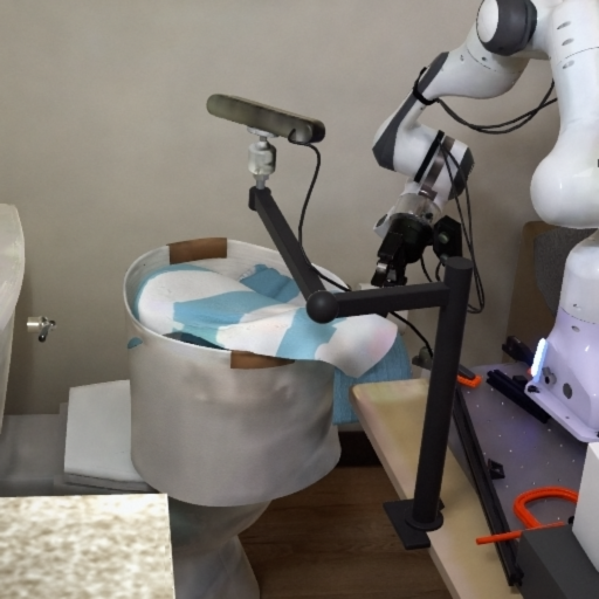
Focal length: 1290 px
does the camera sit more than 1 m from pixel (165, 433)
Yep
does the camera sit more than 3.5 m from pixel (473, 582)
Nope
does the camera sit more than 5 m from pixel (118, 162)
Nope
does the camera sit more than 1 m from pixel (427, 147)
Yep
